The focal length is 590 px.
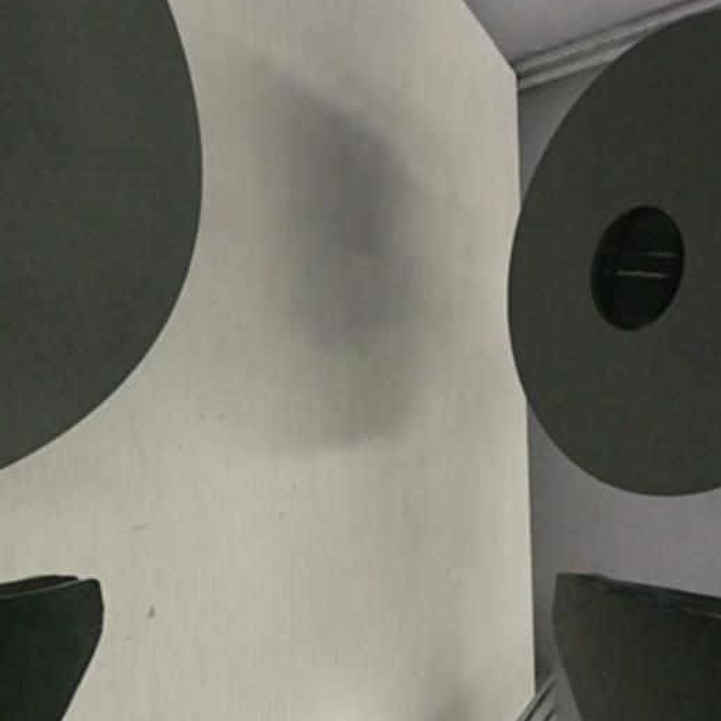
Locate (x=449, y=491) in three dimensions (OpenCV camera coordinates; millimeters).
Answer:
(75, 110, 486)

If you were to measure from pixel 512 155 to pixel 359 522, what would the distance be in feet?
1.591

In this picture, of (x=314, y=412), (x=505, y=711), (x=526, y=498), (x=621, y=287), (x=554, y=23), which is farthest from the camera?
(x=554, y=23)

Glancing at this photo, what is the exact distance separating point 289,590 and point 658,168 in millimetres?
271

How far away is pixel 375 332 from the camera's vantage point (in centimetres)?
40.7

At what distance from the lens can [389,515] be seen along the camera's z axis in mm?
405

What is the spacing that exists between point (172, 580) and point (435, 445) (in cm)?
26.1

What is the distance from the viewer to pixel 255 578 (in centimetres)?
29.4

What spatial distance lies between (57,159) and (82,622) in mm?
114

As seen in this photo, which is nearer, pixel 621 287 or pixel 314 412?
pixel 621 287

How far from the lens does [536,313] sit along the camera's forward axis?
1.084 ft

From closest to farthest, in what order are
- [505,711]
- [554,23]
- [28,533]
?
[28,533], [505,711], [554,23]

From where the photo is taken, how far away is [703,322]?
0.229 meters

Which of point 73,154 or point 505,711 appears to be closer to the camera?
point 73,154

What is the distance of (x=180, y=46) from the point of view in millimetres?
194

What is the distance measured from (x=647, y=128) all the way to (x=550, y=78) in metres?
0.547

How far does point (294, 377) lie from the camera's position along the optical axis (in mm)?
332

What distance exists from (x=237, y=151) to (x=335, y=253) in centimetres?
9.0

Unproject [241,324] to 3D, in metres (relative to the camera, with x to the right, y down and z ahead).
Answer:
(-0.060, -0.018, 0.301)

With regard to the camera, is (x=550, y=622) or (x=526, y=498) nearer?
(x=526, y=498)

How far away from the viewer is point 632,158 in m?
0.267

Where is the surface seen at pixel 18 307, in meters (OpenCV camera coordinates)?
(-0.083, -0.012, 0.145)

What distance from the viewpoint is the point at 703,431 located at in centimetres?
22.7
